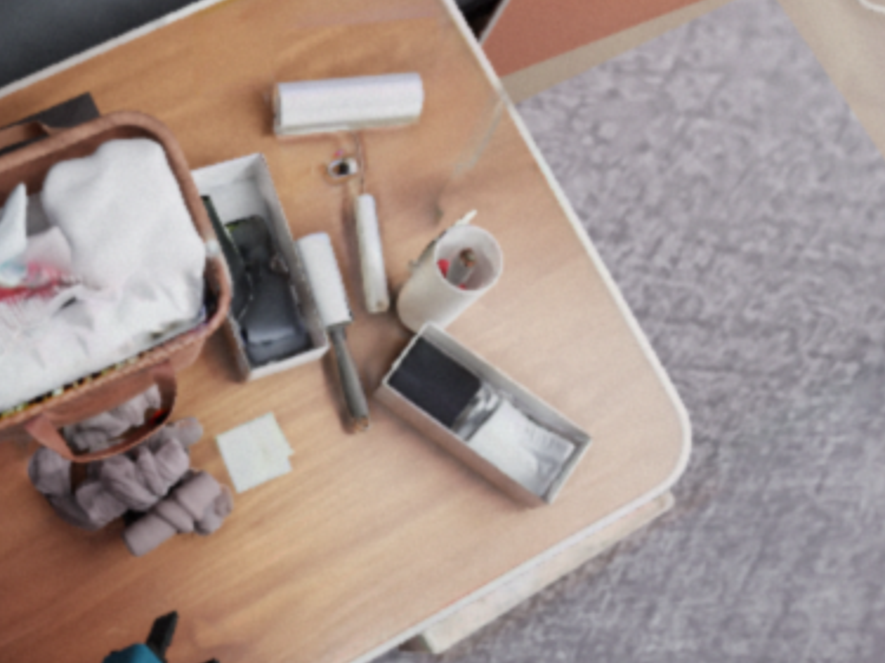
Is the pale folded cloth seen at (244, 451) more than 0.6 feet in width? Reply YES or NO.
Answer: NO
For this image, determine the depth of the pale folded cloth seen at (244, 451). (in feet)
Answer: I'd estimate 4.2 feet.
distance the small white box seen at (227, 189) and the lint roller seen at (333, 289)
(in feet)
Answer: Around 0.6 feet.
